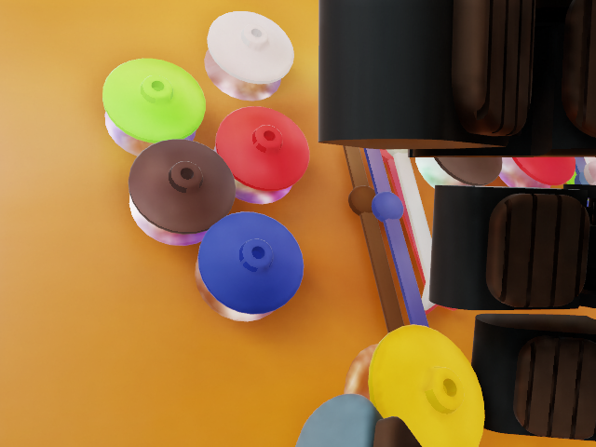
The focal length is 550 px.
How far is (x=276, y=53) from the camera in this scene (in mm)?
150

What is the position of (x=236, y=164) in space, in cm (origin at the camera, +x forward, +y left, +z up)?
(13.2, 1.5, 1.4)

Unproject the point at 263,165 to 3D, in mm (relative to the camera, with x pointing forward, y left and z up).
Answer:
(133, 9, 14)

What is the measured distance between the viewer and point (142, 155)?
125 mm

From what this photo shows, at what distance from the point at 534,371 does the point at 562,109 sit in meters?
0.05

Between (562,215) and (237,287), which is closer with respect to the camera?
(562,215)

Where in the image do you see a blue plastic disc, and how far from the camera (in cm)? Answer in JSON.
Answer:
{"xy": [248, 284], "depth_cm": 11.9}

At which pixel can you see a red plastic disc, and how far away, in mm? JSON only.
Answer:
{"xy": [252, 142], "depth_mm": 134}

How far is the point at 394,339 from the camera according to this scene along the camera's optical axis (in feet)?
0.31

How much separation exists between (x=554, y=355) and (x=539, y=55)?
0.183 feet

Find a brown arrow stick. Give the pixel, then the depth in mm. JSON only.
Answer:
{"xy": [360, 184], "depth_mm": 153}

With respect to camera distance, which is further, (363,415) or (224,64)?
(224,64)

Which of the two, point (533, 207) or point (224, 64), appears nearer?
point (533, 207)

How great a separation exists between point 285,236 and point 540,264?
0.06 meters

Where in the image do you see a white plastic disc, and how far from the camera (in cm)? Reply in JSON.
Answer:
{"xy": [251, 70], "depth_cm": 14.6}

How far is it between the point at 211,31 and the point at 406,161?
0.215 feet

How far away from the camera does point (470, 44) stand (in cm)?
4.3

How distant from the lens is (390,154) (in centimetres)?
16.0

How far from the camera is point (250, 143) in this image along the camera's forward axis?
0.13 meters

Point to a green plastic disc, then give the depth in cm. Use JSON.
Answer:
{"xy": [134, 105], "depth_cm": 12.8}

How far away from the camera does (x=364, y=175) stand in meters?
0.15

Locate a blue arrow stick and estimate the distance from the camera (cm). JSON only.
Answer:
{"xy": [389, 213], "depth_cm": 14.7}

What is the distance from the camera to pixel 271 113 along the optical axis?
142 millimetres
